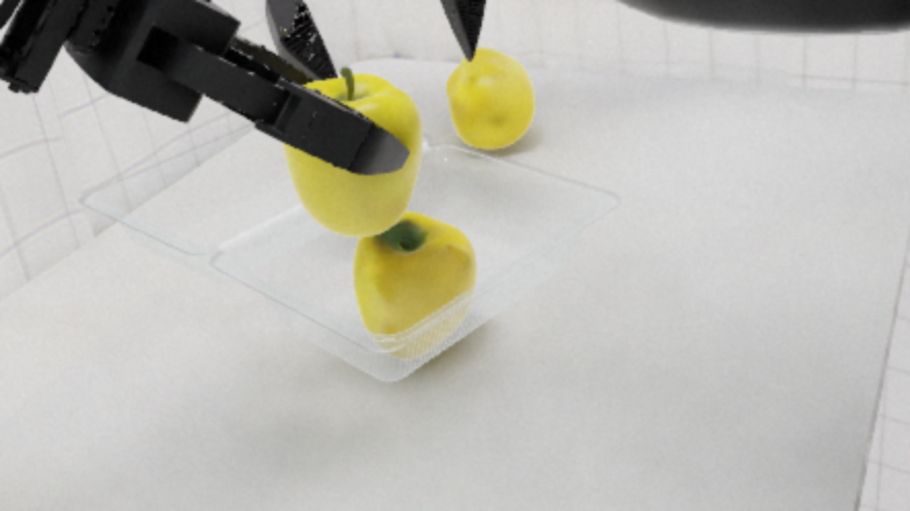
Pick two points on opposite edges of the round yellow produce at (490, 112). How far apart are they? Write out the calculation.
True size ≈ 8.6 cm
Opposite edges: (490, 49), (490, 147)
Size in pixels = 147 - 49 = 98 px
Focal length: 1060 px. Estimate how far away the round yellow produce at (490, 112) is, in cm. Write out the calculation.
Depth = focal length × true size / size in pixels = 1060 × 8.6 / 98 = 93.0 cm
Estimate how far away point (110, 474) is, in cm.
58.7
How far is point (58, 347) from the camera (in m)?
0.708
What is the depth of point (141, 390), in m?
0.656
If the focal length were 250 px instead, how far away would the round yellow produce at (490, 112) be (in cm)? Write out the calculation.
Depth = focal length × true size / size in pixels = 250 × 8.6 / 98 = 21.9 cm
